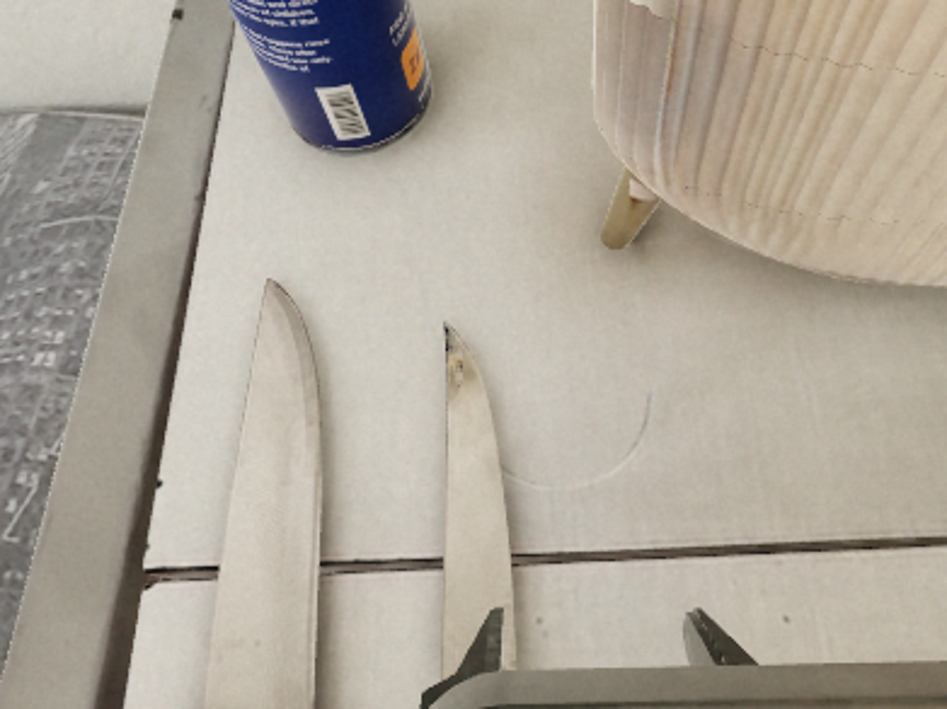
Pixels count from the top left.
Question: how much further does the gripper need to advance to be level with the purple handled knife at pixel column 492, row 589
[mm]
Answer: 56 millimeters

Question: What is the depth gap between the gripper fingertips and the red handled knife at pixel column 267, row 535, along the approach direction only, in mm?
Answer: 68 millimeters

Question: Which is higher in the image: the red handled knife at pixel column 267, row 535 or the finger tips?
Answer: the red handled knife at pixel column 267, row 535

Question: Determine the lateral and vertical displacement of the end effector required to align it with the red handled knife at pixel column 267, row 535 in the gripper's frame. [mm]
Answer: left by 89 millimeters, then down by 18 millimeters

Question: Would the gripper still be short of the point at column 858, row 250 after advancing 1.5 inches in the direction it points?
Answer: yes

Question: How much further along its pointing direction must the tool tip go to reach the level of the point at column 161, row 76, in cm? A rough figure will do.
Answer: 21 centimeters

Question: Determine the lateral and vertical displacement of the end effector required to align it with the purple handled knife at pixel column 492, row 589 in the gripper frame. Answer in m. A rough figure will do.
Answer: left by 0.02 meters, then down by 0.03 meters

